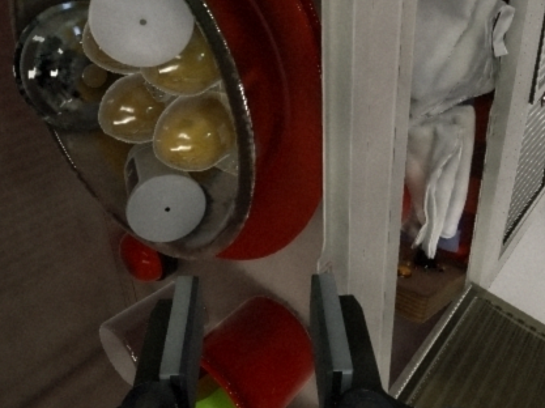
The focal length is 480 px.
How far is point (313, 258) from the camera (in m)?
0.338
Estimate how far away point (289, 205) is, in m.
0.288
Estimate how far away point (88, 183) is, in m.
0.328
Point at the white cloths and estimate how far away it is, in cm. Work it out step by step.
Pixel: (438, 196)
Endpoints: (430, 257), (443, 111)
Apparent span = sqrt((443 - 430)**2 + (257 - 111)**2) = 147 px
Actual span ~ 15.2 cm
Distance from the camera = focal length * actual span / apparent span = 480 * 15.2 / 147 = 49.6 cm
